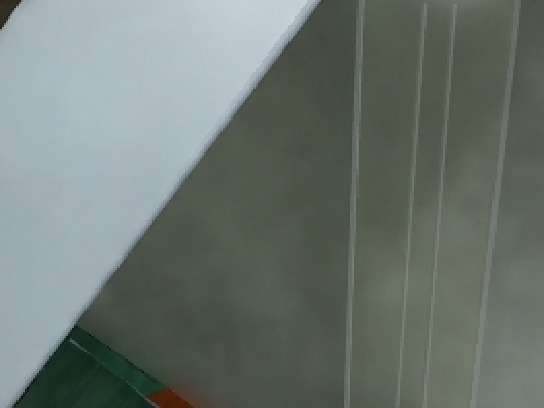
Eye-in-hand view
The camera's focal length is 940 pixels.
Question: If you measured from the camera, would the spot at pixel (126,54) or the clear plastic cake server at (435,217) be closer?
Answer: spot at pixel (126,54)

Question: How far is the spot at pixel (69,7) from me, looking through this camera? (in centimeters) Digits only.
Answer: 6.4

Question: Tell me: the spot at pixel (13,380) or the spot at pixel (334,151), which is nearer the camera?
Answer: spot at pixel (13,380)

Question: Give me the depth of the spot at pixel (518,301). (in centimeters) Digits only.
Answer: 17.7

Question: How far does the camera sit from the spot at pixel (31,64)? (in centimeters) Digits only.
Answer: 6.5

